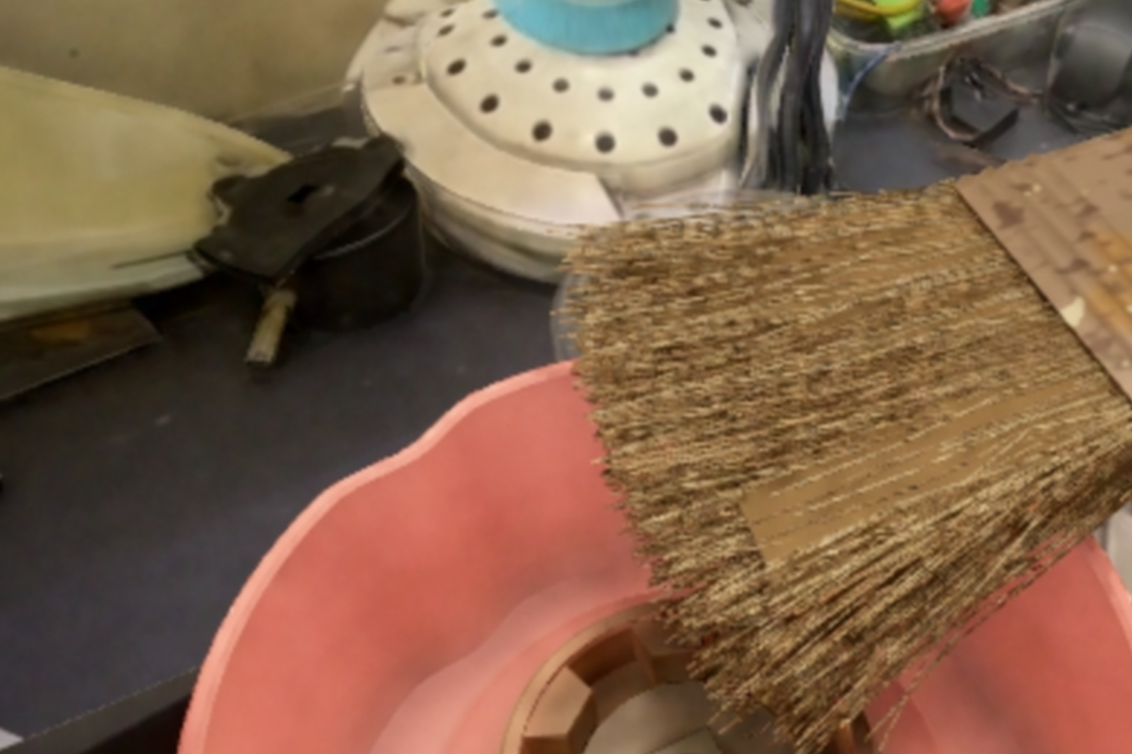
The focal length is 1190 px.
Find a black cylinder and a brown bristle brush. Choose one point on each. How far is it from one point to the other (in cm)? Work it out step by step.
Black cylinder: at (333, 216), depth ≈ 34.6 cm
Brown bristle brush: at (871, 499), depth ≈ 9.9 cm
Gap across the image ≈ 13.9 cm
Depth gap = 34.6 - 9.9 = 24.7 cm
Total distance = √(gap across the image² + depth gap²) = √(13.9² + 24.7²) = 28.3 cm
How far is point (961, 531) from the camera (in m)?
0.096
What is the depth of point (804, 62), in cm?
34.9
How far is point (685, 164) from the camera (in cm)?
37.4
